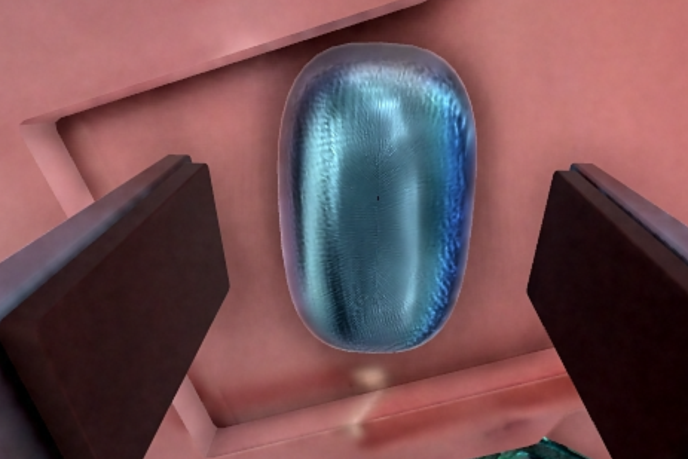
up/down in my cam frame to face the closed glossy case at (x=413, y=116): up
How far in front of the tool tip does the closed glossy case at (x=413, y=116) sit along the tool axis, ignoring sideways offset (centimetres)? 0.9 centimetres
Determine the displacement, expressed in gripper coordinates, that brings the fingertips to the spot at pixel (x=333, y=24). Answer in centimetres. left 0.8 centimetres, then up 3.0 centimetres, then forward 2.3 centimetres
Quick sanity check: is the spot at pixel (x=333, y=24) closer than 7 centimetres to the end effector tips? yes
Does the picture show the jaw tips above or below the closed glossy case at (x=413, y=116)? below
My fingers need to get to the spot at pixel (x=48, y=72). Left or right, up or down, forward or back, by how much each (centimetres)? left 5.8 centimetres, then up 2.3 centimetres, then forward 1.7 centimetres
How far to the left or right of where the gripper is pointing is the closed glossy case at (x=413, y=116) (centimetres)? right 0.6 centimetres
